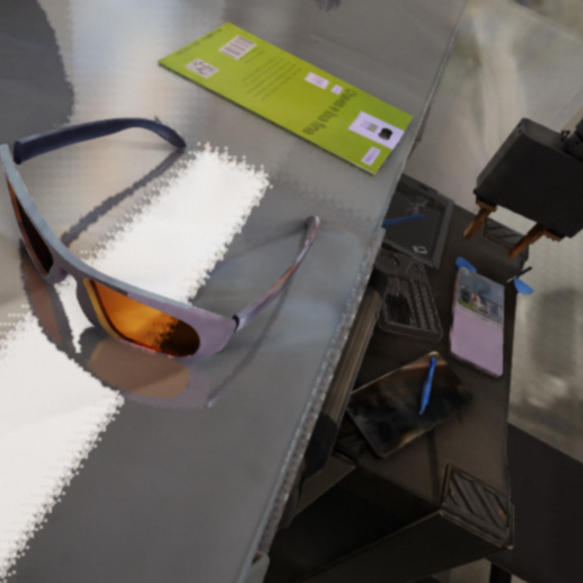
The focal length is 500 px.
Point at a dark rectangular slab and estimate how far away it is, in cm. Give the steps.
Location: (385, 429)
Endpoints: (389, 373), (426, 432)
Size in pixels = √((426 - 389)² + (432 - 373)²) = 70 px
Actual size ≈ 7.6 cm
Depth = focal length × actual size / size in pixels = 500 × 7.6 / 70 = 54.3 cm
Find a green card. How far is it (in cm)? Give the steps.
Location: (323, 120)
Endpoints: (191, 41), (395, 146)
Size in pixels = √((395 - 191)² + (146 - 41)²) = 229 px
Actual size ≈ 19.4 cm
Depth = focal length × actual size / size in pixels = 500 × 19.4 / 229 = 42.4 cm
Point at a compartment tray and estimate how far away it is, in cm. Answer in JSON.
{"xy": [427, 330], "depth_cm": 62.5}
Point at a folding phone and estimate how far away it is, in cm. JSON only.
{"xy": [484, 347], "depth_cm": 64.1}
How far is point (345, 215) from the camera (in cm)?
33.8
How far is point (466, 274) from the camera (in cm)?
71.4
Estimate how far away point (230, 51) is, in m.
0.43
